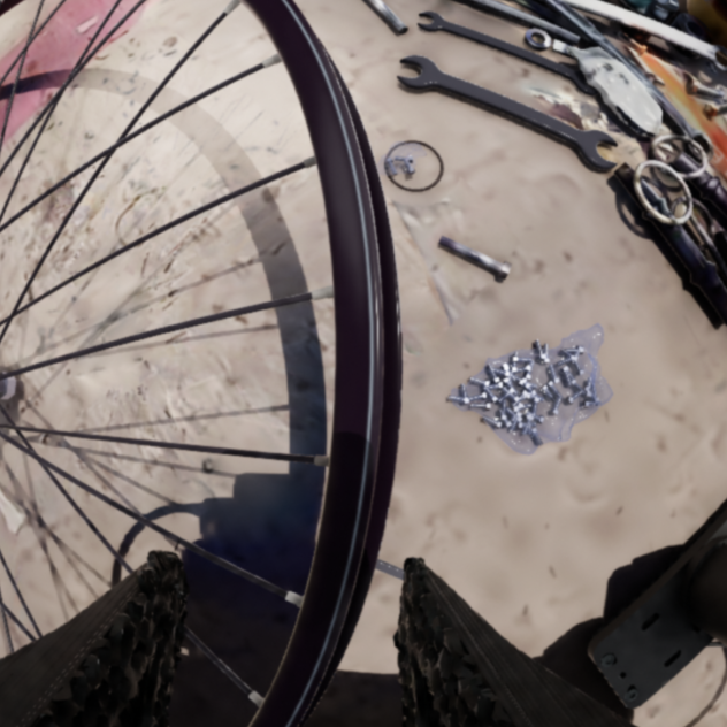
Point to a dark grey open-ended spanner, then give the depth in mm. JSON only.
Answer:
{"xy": [569, 136], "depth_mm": 313}

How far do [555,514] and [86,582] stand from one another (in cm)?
31.6

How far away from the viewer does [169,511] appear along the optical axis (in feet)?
0.990

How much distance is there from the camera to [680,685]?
0.929 feet

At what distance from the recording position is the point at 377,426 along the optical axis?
0.129m

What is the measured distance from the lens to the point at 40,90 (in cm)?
33.6

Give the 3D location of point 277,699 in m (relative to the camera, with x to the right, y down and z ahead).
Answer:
(-0.024, 0.101, 0.131)

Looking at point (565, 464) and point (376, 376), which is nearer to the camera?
point (376, 376)

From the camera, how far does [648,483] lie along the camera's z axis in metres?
0.299

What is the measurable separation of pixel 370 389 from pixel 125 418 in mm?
237

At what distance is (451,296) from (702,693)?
0.355 m

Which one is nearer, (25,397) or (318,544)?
(318,544)

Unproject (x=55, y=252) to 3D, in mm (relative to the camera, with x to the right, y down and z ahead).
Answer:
(-216, -86, 320)

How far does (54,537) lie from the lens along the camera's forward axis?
301 mm

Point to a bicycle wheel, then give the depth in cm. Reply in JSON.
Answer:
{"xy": [376, 343], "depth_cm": 13.1}

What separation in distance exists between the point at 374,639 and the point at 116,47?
0.483m

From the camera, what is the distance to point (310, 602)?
5.18 inches

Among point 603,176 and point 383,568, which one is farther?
point 603,176

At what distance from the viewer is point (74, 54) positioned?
339 mm
